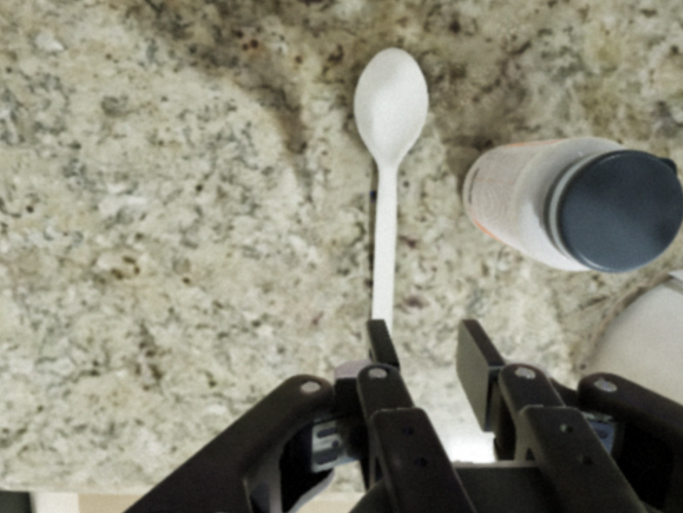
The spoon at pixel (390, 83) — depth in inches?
9.1 inches
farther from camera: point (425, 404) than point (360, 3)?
yes
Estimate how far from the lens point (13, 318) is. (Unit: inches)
10.4 inches
